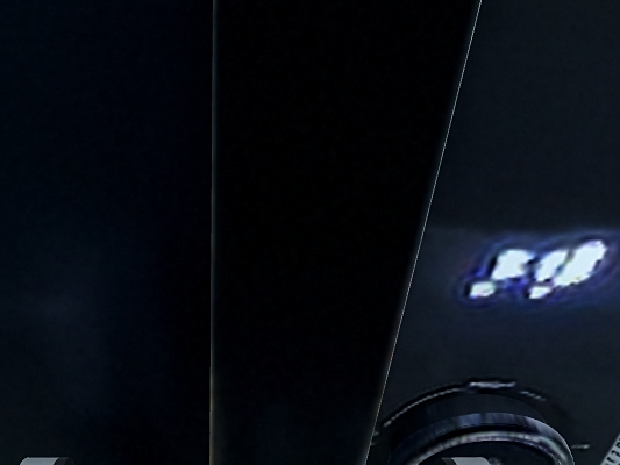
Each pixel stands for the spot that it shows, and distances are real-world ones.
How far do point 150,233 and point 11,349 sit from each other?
0.050 meters

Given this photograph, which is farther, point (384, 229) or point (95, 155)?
point (95, 155)

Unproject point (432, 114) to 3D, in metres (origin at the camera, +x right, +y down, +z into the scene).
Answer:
(0.012, -0.012, 0.061)

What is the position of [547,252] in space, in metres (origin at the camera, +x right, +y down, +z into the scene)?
(0.048, 0.004, 0.127)

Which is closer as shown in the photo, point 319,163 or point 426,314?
point 319,163

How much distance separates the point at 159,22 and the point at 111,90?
15 millimetres

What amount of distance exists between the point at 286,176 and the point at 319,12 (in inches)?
0.69

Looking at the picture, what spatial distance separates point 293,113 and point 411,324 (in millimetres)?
87

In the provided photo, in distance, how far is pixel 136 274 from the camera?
4.77 inches

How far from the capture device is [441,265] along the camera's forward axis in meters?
0.127

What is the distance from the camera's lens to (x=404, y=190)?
6.6 centimetres

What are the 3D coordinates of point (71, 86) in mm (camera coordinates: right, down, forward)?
(-42, -25, 98)

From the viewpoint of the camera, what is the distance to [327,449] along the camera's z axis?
0.091 m

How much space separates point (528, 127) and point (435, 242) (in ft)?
0.093

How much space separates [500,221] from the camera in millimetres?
122

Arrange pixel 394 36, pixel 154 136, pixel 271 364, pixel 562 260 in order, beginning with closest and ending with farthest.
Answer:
pixel 394 36
pixel 271 364
pixel 154 136
pixel 562 260

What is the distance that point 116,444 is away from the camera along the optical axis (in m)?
0.152

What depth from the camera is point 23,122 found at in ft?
0.330

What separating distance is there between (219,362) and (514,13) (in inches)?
2.87

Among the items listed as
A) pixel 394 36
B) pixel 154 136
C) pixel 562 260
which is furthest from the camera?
pixel 562 260

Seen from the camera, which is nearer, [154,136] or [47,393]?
[154,136]

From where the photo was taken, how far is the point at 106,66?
0.316ft

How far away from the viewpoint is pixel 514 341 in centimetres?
14.1
